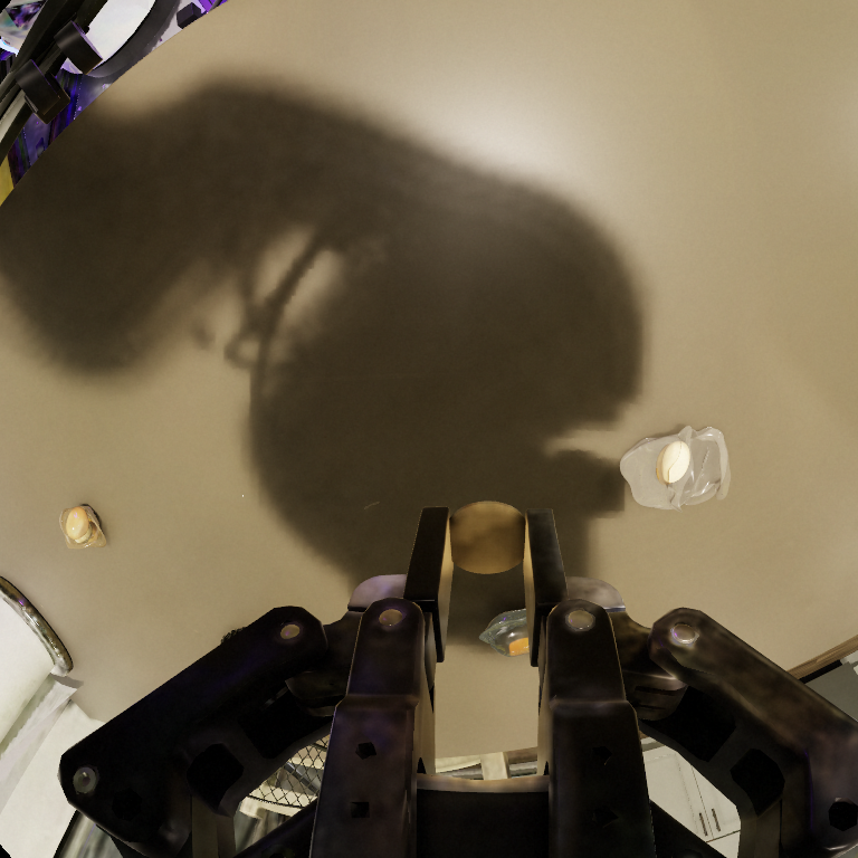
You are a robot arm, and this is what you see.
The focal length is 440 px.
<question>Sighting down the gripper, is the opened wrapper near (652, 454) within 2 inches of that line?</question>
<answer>no</answer>
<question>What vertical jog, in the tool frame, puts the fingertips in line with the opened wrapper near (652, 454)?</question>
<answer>0.9 inches down.</answer>
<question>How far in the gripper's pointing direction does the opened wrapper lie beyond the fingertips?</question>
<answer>4.1 inches forward.</answer>
